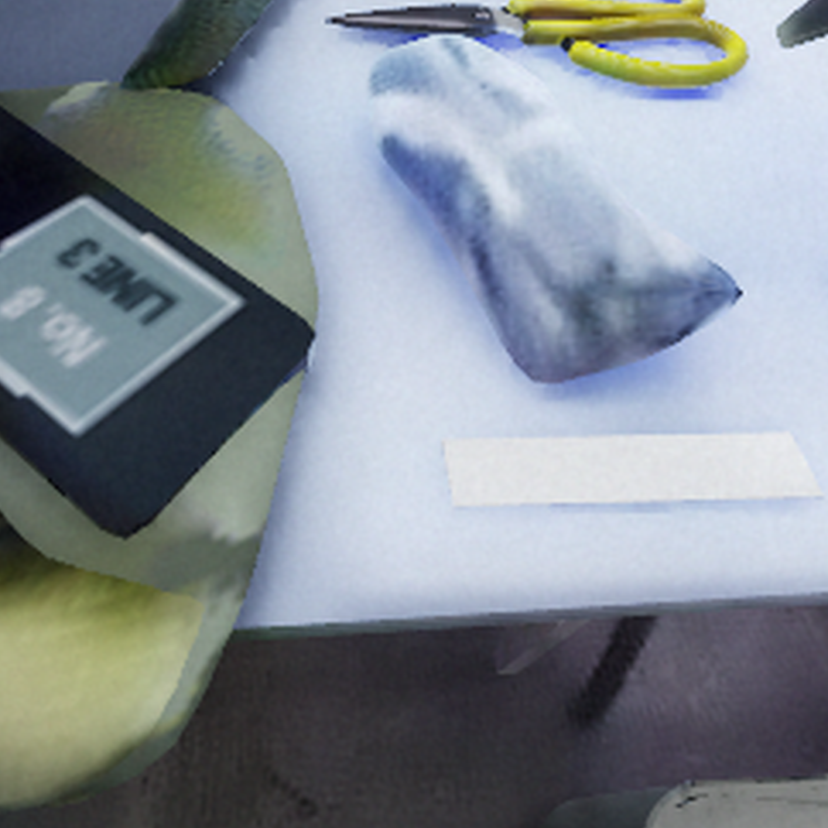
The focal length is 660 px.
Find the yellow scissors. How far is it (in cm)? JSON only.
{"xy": [535, 15], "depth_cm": 32.0}
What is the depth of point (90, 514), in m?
0.15
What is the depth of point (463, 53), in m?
0.24
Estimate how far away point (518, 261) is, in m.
0.20
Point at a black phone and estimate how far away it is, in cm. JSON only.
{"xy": [107, 292], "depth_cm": 18.8}
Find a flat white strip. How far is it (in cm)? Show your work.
Position in the image: (730, 470)
Edges: (448, 473), (807, 465)
Size in the image = √((807 − 448)² + (473 − 465)²) = 359 px
Physical size ≈ 10.1 cm
Depth = focal length × physical size ÷ size in the image = 660 × 10.1 ÷ 359 = 18.6 cm
